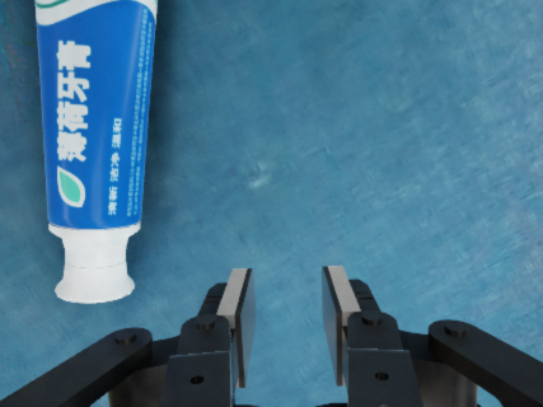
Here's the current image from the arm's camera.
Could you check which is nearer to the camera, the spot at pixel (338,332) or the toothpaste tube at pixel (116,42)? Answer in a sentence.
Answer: Between the spot at pixel (338,332) and the toothpaste tube at pixel (116,42), the lens is nearest to the spot at pixel (338,332).
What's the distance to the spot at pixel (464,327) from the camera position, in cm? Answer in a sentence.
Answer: Seen from the camera, the spot at pixel (464,327) lies at a depth of 10.4 cm.
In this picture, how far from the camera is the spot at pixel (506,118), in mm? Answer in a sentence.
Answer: The spot at pixel (506,118) is at a depth of 199 mm.
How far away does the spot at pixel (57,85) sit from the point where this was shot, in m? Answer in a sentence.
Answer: Relative to the camera, the spot at pixel (57,85) sits at a depth of 0.173 m.
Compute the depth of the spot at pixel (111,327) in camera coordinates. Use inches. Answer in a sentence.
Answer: The depth of the spot at pixel (111,327) is 9.0 in.
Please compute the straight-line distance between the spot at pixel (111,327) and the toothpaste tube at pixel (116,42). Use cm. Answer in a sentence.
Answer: In the real scene, the spot at pixel (111,327) and the toothpaste tube at pixel (116,42) are separated by 13.8 cm, point to point.
